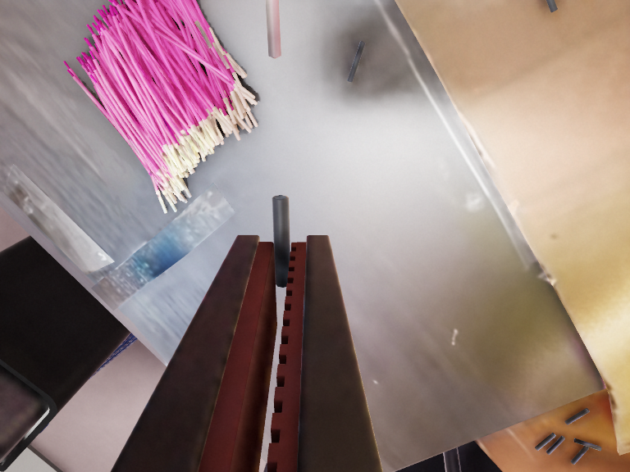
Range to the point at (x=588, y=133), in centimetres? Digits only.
24.2
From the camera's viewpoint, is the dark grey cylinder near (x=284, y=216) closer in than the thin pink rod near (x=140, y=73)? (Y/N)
Y
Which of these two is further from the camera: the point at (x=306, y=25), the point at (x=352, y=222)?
point at (x=352, y=222)
